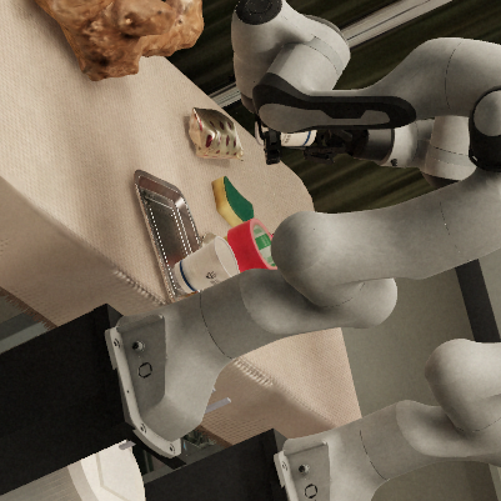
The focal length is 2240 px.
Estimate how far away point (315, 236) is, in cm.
308.3
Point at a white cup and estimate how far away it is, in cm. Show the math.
Location: (211, 261)
Edge pixels: (177, 280), (232, 252)
Apparent span = √((232 - 177)² + (280 - 252)²) = 62 px
Real span ≈ 10.4 cm
Depth = focal length × real span / apparent span = 2240 × 10.4 / 62 = 375.7 cm
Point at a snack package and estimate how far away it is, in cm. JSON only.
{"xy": [225, 140], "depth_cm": 395.4}
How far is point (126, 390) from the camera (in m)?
3.203
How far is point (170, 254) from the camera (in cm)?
362.3
